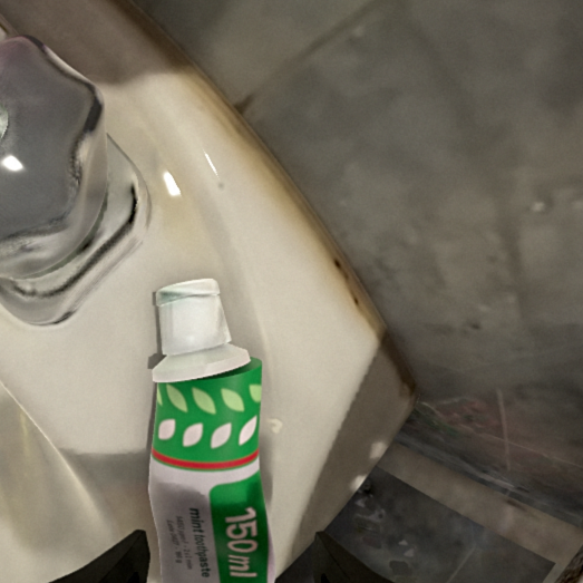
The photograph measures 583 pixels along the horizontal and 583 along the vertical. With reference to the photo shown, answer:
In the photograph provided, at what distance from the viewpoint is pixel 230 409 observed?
0.09m

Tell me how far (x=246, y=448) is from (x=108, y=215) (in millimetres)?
76

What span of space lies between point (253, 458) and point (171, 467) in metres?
0.03

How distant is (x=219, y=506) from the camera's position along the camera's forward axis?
83 mm

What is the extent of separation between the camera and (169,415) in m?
0.09

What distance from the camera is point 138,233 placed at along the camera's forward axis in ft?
0.30

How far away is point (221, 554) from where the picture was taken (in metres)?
0.09

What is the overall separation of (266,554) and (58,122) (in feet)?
0.43

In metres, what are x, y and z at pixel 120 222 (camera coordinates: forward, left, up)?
(0.080, 0.045, 0.019)

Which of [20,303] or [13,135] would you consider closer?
[13,135]

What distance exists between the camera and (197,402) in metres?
0.09

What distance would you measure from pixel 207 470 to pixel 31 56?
105mm

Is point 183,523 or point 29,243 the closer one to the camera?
point 29,243

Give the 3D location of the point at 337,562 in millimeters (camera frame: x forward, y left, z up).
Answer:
(65, -15, -68)

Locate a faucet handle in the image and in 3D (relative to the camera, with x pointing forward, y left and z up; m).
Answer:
(32, 151), at (0.035, 0.036, 0.021)

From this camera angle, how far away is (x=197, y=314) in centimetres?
8.8

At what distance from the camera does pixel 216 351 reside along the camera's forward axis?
0.290ft

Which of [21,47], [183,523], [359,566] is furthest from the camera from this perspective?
[183,523]
